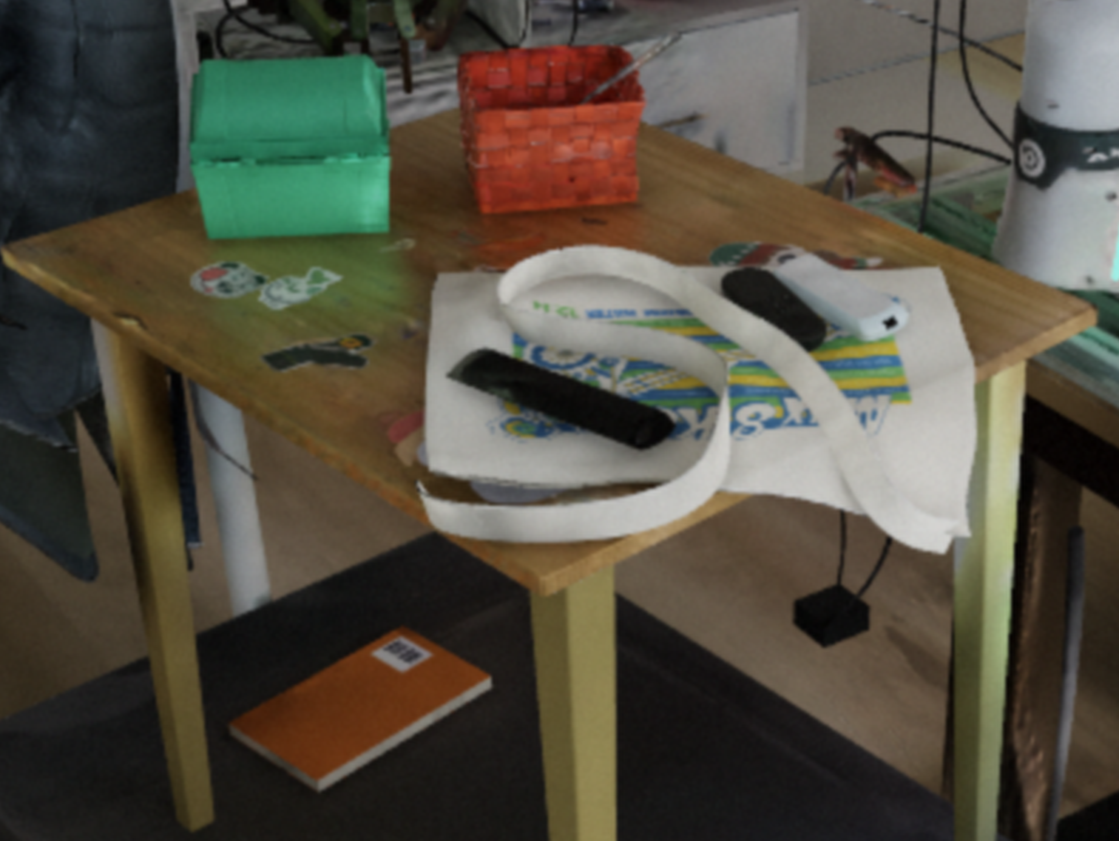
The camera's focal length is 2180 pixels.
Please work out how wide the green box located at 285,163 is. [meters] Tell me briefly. Around 0.14 m across.
